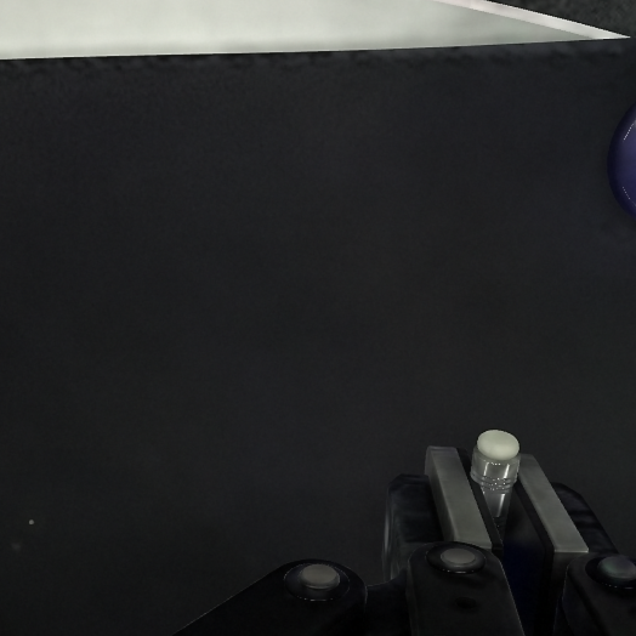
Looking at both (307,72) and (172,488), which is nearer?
(307,72)

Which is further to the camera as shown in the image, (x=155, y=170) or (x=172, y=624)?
(x=172, y=624)

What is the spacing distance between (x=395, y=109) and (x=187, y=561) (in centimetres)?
10.8

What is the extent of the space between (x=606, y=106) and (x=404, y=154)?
4.0cm

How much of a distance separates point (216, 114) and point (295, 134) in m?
0.02

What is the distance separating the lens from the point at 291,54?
7.04 inches

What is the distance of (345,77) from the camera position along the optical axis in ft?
0.59

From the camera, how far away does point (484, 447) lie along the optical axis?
14.4 cm

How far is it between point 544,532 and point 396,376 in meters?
0.07

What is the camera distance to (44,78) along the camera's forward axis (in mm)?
179

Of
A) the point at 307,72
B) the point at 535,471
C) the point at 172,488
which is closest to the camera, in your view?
the point at 535,471

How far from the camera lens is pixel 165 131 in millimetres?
183

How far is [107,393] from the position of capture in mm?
198

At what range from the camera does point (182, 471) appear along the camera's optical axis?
7.98 inches

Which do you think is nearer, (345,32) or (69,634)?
(345,32)

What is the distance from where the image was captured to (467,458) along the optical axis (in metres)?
0.15

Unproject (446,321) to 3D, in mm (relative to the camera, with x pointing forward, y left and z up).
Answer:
(194, -27, -1)

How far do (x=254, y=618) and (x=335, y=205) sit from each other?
3.95 inches

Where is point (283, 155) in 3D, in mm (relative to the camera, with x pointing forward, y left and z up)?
(184, 7, 32)

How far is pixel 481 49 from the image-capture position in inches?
7.05

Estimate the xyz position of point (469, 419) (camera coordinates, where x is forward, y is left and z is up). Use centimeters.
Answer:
(20.0, -3.2, -2.2)

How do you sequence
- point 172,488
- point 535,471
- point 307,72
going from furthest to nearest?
point 172,488, point 307,72, point 535,471
